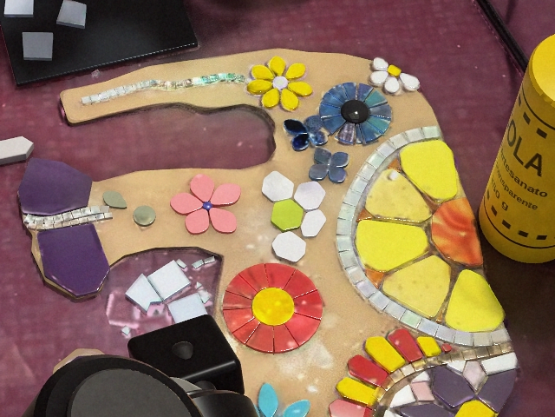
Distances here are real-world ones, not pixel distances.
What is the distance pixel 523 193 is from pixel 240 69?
0.723 ft

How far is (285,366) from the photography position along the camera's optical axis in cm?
90.3

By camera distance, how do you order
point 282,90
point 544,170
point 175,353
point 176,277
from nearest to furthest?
point 175,353, point 544,170, point 176,277, point 282,90

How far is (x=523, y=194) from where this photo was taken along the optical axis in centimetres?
89.3

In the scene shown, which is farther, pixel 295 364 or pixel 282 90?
pixel 282 90

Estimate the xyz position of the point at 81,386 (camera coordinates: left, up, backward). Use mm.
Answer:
(63, -57, -492)

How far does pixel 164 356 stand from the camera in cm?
68.3

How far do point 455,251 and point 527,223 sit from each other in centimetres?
5.4

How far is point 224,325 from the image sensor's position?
2.996 ft

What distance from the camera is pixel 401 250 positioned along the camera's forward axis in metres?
0.946

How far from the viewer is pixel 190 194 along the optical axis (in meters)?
0.955

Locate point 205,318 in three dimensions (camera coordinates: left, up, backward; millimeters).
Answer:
(33, -50, -702)

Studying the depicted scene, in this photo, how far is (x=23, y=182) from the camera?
95.1 cm

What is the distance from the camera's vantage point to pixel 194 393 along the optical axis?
560 millimetres

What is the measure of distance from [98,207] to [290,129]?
5.31 inches

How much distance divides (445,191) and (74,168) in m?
0.233

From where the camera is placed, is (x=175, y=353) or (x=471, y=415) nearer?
(x=175, y=353)
